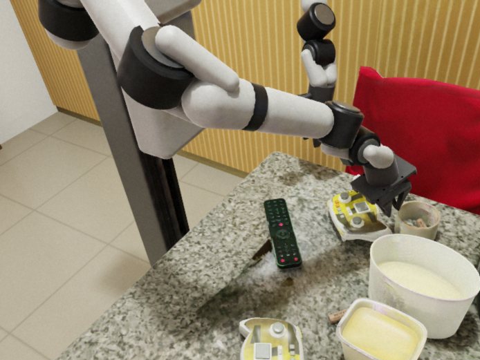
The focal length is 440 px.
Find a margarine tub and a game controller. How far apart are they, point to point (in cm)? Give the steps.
Margarine tub: at (380, 354), depth ~ 64.4 cm
Game controller: at (260, 353), depth ~ 66.5 cm
Offset in the image plane ~ 17.8 cm
Depth offset = 66.5 - 64.4 = 2.1 cm
Total distance = sqrt(offset in the image plane**2 + depth offset**2) = sqrt(17.8**2 + 2.1**2) = 17.9 cm
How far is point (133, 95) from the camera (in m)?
0.524
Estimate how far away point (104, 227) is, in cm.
202.4
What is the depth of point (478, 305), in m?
0.736
